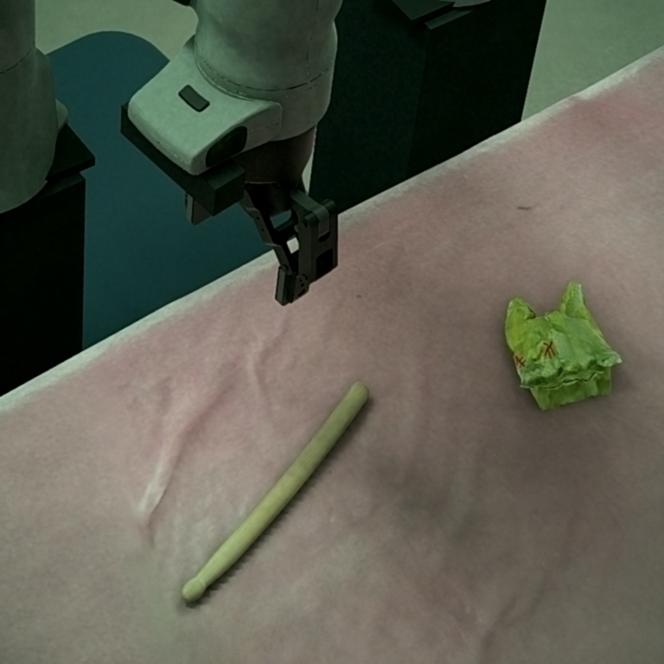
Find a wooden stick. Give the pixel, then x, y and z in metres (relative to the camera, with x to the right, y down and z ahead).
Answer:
(297, 470), at (-0.026, 0.104, 1.826)

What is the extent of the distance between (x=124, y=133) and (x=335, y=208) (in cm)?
14.5

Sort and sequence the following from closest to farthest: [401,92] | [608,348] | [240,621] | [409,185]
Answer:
[240,621] → [608,348] → [409,185] → [401,92]

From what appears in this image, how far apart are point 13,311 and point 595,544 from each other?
565 mm

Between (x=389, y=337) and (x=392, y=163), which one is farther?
(x=392, y=163)

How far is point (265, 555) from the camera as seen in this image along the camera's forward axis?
179.3cm

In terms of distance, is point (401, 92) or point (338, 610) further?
point (401, 92)

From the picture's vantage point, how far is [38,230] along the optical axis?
2.03 m

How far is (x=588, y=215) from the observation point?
2043 millimetres

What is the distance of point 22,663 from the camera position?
5.628 feet

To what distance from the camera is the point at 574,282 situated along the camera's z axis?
199.3 centimetres

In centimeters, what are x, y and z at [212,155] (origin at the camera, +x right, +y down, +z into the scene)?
(-7.3, -10.8, 148.9)

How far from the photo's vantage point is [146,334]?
6.290 feet

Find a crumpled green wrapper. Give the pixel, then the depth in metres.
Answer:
(540, 349), 1.906 metres

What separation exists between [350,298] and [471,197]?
0.16m

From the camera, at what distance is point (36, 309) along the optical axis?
2.10 metres

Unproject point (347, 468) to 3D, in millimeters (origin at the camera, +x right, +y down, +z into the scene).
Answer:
(12, 103, 1851)

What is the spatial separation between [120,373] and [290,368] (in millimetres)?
132

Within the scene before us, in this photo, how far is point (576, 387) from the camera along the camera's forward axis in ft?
6.27
